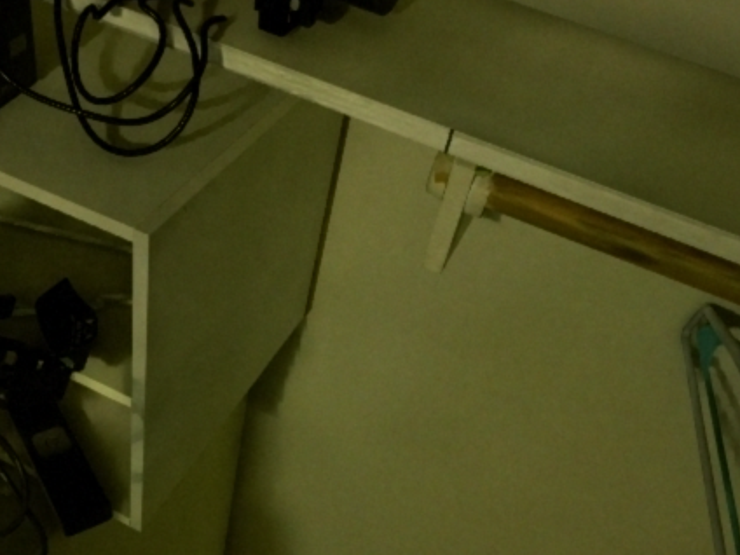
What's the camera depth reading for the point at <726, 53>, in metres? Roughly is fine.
about 0.78 m
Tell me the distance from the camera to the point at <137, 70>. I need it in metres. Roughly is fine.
about 0.77 m
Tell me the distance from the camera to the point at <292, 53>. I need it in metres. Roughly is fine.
about 0.65 m
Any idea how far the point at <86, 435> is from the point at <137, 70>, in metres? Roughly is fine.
about 0.39 m
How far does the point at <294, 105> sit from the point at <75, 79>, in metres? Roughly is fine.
about 0.20 m
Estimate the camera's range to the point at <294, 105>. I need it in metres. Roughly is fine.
about 0.77 m
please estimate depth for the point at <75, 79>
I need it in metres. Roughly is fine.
about 0.65 m
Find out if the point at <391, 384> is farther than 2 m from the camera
no
